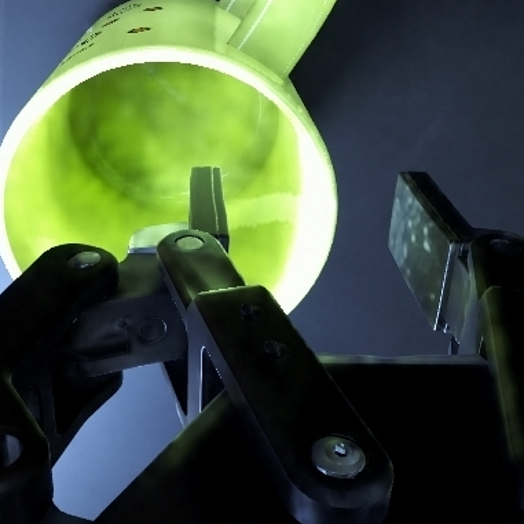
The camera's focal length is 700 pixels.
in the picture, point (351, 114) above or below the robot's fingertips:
above
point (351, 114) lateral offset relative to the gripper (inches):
1.3 right
